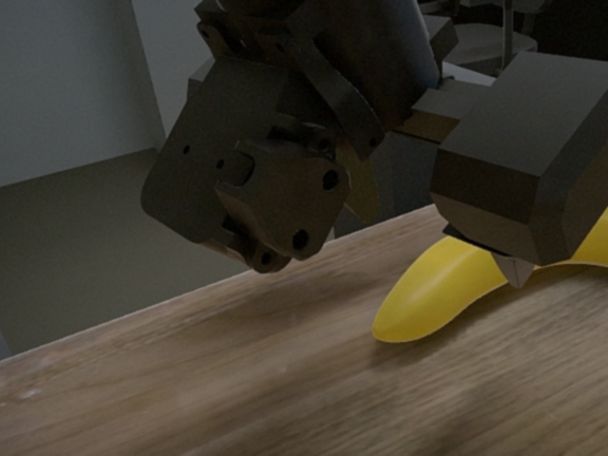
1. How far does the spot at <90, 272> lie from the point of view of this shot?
208.2 centimeters
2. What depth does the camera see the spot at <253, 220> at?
16.3 centimeters
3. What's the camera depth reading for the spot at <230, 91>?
19.7 centimeters
